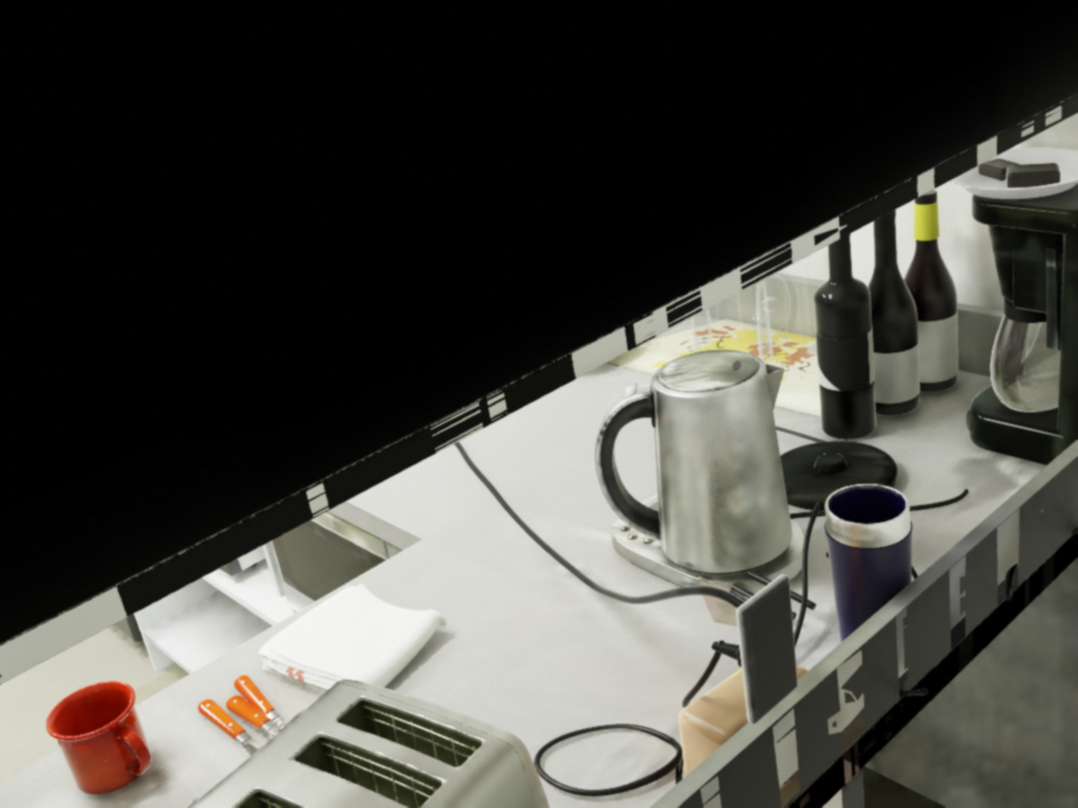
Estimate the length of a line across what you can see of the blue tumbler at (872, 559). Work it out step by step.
True span: about 7.9 cm
Opposite edges: (829, 565), (911, 554)
Apparent span = sqrt((911 - 829)^2 + (565 - 554)^2) = 83 px
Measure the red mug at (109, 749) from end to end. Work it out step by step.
True span: about 11.5 cm
Opposite edges: (79, 689), (127, 784)
Apparent span = sqrt((127 - 79)^2 + (784 - 689)^2) = 106 px
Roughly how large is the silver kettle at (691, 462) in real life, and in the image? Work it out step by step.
True span: about 24.9 cm
Opposite edges: (686, 355), (697, 572)
Apparent span = sqrt((697 - 686)^2 + (572 - 355)^2) = 217 px
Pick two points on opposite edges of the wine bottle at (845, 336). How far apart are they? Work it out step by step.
True span: about 7.4 cm
Opposite edges: (816, 338), (872, 335)
Apparent span = sqrt((872 - 816)^2 + (338 - 335)^2) = 56 px
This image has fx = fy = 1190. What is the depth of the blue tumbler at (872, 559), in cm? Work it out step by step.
Depth = focal length * true span / apparent span = 1190 * 7.9 / 83 = 113.3 cm
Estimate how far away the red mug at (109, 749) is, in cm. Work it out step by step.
Depth = focal length * true span / apparent span = 1190 * 11.5 / 106 = 129.1 cm
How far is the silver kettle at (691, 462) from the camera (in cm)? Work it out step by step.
Depth = focal length * true span / apparent span = 1190 * 24.9 / 217 = 136.5 cm
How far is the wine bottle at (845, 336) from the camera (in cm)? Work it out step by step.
Depth = focal length * true span / apparent span = 1190 * 7.4 / 56 = 157.2 cm
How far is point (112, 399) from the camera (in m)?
0.563
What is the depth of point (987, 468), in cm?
153.9
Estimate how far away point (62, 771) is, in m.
1.278
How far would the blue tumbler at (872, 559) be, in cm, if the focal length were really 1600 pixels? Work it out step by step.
Depth = focal length * true span / apparent span = 1600 * 7.9 / 83 = 152.3 cm
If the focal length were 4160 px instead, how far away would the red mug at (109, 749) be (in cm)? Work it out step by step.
Depth = focal length * true span / apparent span = 4160 * 11.5 / 106 = 451.3 cm
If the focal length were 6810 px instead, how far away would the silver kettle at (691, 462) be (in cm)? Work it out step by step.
Depth = focal length * true span / apparent span = 6810 * 24.9 / 217 = 781.4 cm
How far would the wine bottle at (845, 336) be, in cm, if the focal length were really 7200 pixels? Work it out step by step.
Depth = focal length * true span / apparent span = 7200 * 7.4 / 56 = 951.4 cm
